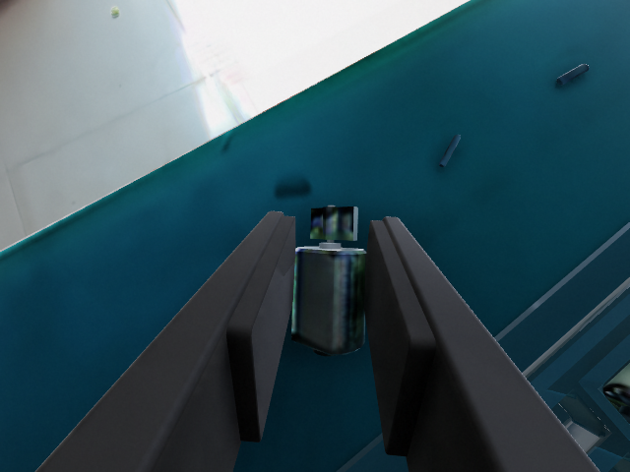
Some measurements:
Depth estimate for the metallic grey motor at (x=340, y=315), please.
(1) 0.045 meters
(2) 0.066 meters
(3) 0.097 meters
2
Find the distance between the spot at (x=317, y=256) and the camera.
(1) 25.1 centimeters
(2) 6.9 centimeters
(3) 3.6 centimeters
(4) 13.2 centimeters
2
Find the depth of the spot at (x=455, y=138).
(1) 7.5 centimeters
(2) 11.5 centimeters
2
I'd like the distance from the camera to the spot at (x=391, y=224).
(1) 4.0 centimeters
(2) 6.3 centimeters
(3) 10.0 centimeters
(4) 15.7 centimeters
2
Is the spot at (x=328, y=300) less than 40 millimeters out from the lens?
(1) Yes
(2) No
2
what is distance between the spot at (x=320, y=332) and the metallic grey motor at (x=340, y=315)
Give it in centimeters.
0.7 centimeters
